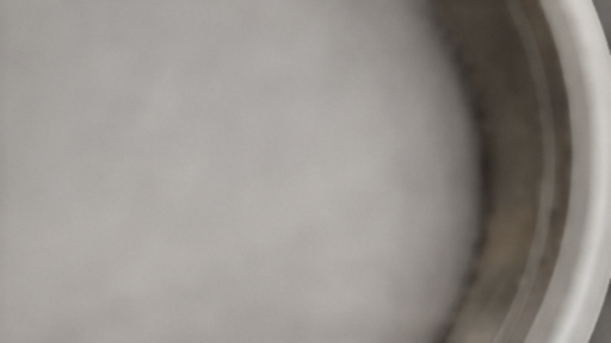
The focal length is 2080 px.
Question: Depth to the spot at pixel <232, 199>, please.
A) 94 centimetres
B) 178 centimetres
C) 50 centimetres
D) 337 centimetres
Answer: C) 50 centimetres

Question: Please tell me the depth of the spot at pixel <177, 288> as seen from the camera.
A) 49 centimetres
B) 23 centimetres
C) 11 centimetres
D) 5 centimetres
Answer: A) 49 centimetres

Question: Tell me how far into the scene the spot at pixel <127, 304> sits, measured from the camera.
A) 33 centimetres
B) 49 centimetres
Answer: B) 49 centimetres

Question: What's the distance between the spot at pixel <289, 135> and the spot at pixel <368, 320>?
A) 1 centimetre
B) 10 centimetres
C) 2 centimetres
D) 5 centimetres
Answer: D) 5 centimetres

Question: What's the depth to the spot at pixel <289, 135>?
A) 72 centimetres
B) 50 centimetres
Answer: B) 50 centimetres

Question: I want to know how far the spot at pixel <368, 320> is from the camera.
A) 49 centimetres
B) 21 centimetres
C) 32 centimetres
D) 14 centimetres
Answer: A) 49 centimetres

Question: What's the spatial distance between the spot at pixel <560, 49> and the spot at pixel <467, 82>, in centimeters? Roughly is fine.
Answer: 3 centimetres.

